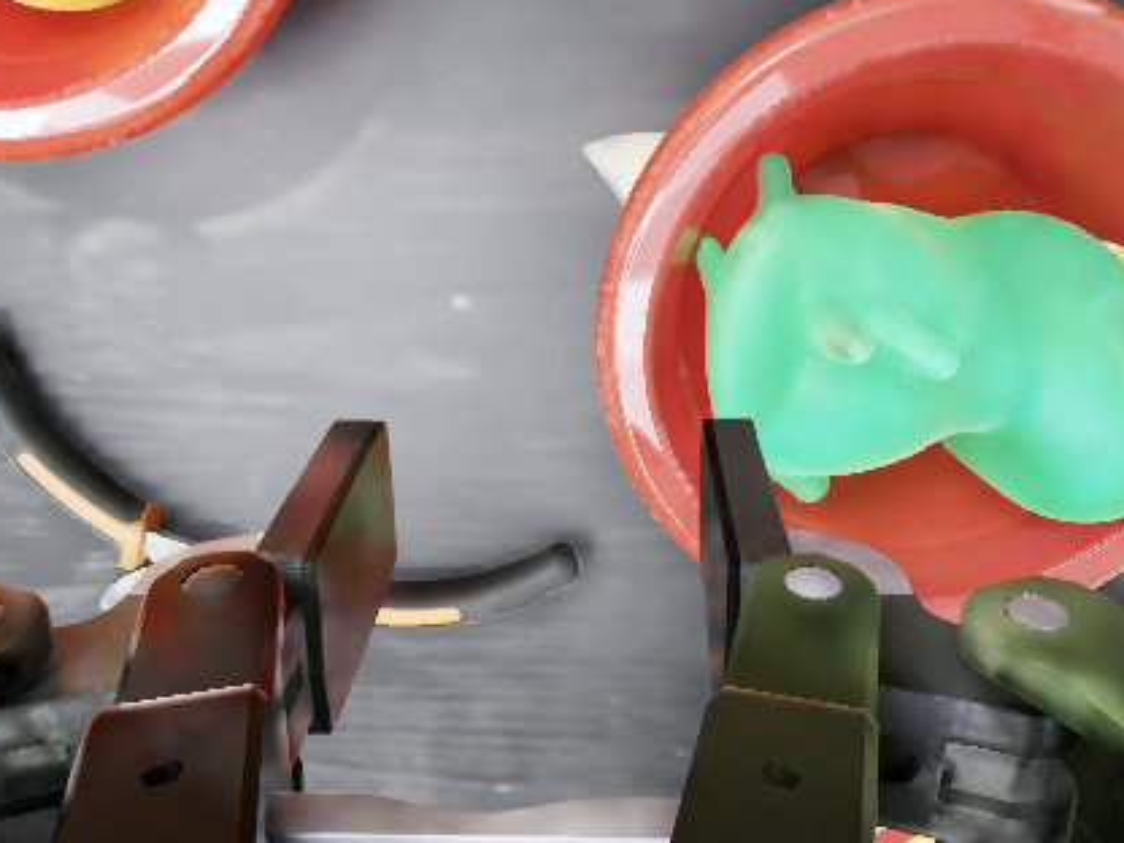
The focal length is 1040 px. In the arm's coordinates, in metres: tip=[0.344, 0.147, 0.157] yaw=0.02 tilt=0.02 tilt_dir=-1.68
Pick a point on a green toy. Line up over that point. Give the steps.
Green toy: pixel (1057, 328)
Where the gripper would land: (581, 204)
Gap right in the picture ≈ 0.116 m
Gap up in the picture ≈ -0.015 m
Picture right, in the arm's axes = (cos(yaw), sin(yaw)) = (cos(0.02), sin(0.02)) = (1.000, 0.020)
Picture up, in the arm's axes = (-sin(yaw), cos(yaw)) = (-0.020, 1.000)
Move = gap right × picture right + gap up × picture up = 0.116 × (1.000, 0.020) + (-0.015) × (-0.020, 1.000) = (0.116, -0.013) m
Target = tip + move = (0.344, 0.147) + (0.116, -0.013) = (0.460, 0.134) m
Distance to move = √(0.116² + (-0.013)²) = 0.117 m
Lined up before moving (within 0.02 m)? 0.117 ≥ 0.02, so no
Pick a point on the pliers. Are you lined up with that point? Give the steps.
Pliers: pixel (120, 522)
Where the gripper would land: (581, 204)
Gap right in the picture ≈ -0.144 m
Gap up in the picture ≈ -0.097 m
Picture right, in the arm's axes = (cos(yaw), sin(yaw)) = (cos(0.02), sin(0.02)) = (1.000, 0.020)
Picture up, in the arm's axes = (-sin(yaw), cos(yaw)) = (-0.020, 1.000)
Move = gap right × picture right + gap up × picture up = -0.144 × (1.000, 0.020) + (-0.097) × (-0.020, 1.000) = (-0.142, -0.100) m
Target = tip + move = (0.344, 0.147) + (-0.142, -0.100) = (0.202, 0.047) m
Distance to move = √((-0.142)² + (-0.100)²) = 0.174 m
Lined up (within 0.02 m)? 0.174 ≥ 0.02, so no
